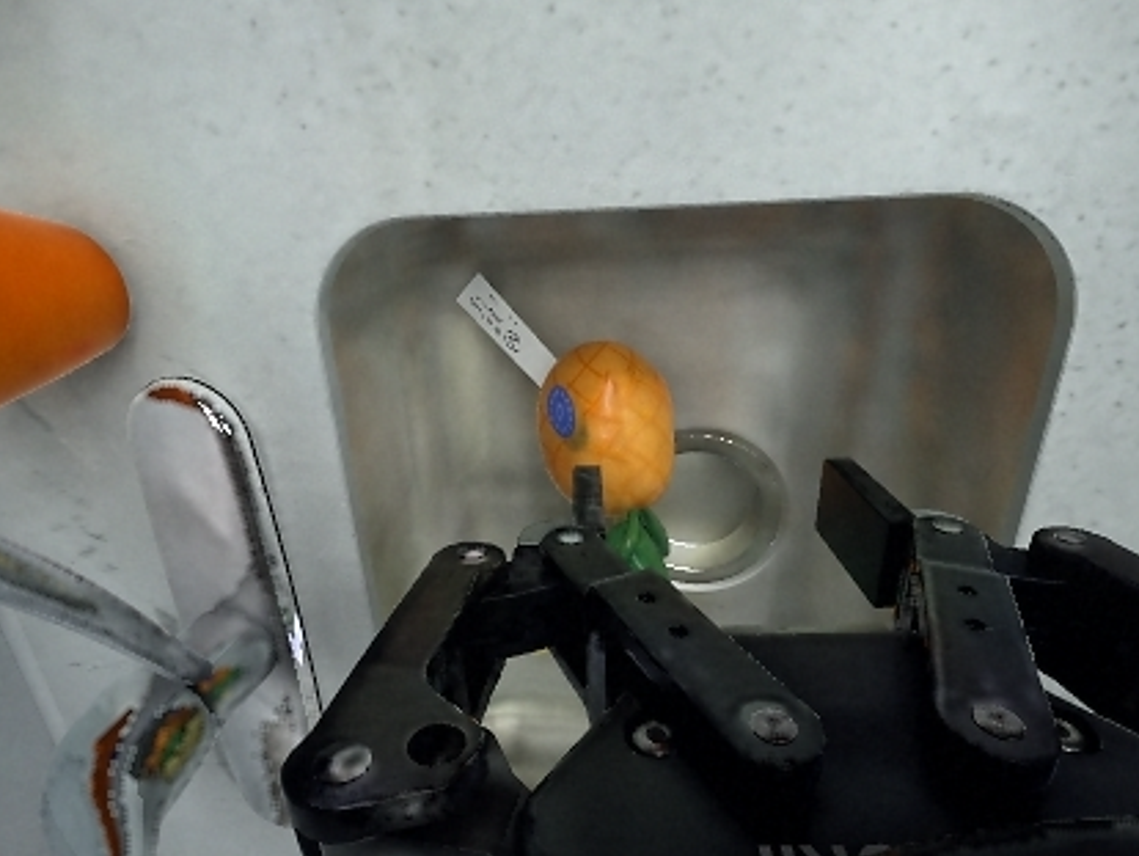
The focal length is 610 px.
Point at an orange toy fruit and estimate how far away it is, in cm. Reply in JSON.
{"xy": [587, 403], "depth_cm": 31.5}
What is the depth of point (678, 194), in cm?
20.4
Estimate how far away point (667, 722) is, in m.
0.08
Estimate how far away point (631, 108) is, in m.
0.20
